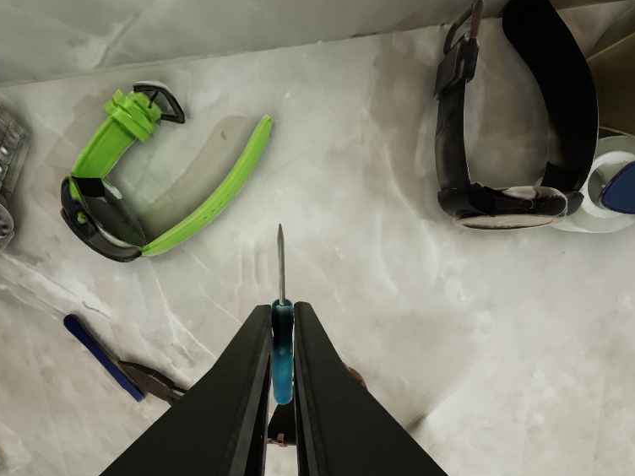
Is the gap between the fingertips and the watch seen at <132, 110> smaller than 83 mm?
nope

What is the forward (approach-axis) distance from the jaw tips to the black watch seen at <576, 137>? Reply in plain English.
Approximately 90 mm.

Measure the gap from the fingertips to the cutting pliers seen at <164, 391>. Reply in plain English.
About 160 mm straight-line.

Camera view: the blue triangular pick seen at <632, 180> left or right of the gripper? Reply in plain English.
Going by the photo, right.

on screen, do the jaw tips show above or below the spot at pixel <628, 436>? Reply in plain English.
The jaw tips appear above the spot at pixel <628, 436> in the picture.

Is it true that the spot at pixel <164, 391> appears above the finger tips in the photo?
Nope.

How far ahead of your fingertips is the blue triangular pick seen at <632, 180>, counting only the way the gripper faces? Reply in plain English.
The blue triangular pick seen at <632, 180> is 82 mm ahead.

